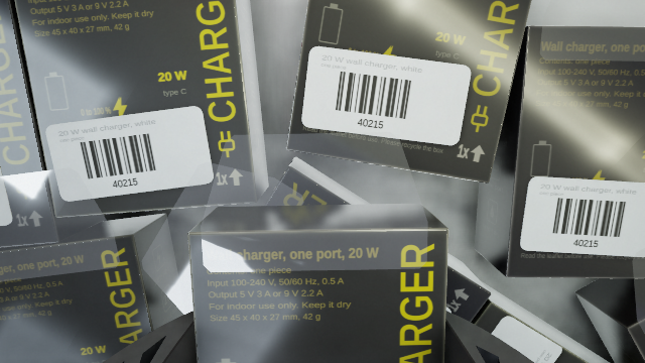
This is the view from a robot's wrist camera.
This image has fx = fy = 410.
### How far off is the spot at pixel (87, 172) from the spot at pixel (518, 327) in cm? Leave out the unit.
16.9

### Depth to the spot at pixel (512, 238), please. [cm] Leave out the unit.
15.0

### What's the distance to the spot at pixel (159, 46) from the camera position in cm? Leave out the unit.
13.9

